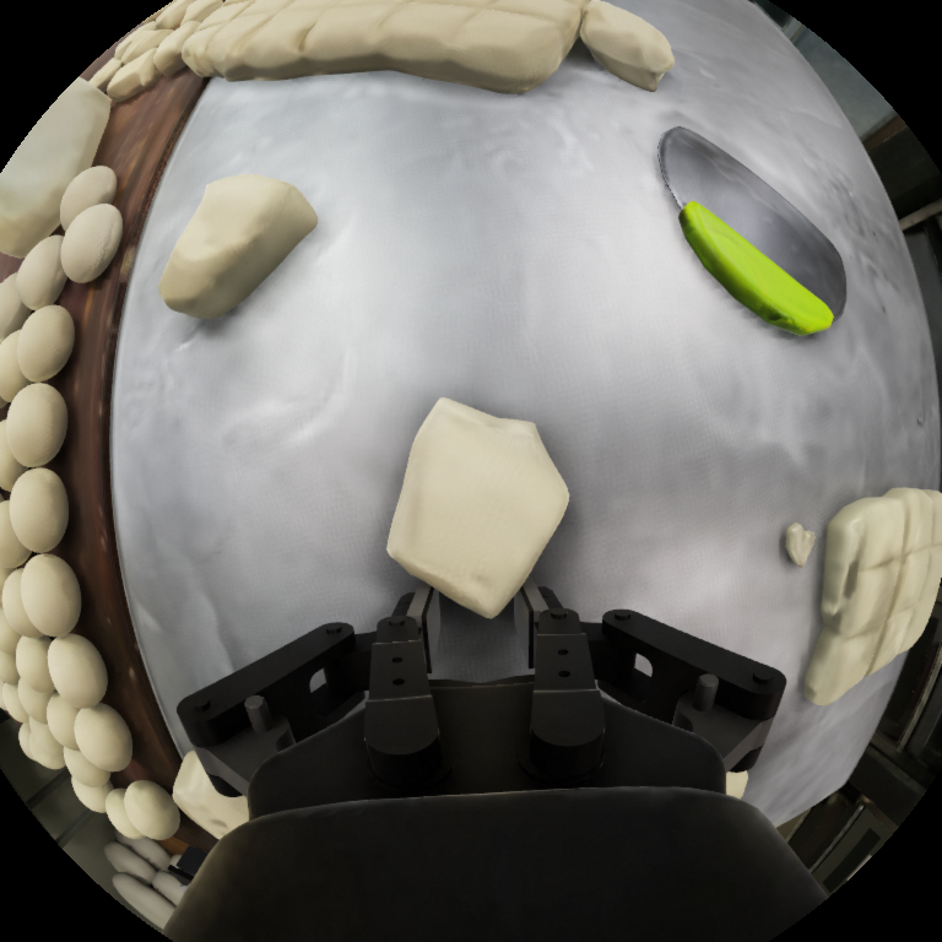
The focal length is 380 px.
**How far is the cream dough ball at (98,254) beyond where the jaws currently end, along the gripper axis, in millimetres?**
approx. 7 mm

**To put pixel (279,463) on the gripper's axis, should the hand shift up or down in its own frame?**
up

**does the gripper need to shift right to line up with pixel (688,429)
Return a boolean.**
true

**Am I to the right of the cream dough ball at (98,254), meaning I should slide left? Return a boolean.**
true

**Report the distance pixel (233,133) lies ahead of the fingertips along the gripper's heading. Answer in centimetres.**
approx. 2.0 cm

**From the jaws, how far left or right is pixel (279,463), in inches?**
left: 3.5 in

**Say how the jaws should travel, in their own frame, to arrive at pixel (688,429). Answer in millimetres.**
right: 99 mm, up: 72 mm, forward: 16 mm

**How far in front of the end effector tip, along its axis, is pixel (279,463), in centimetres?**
approx. 1.7 cm

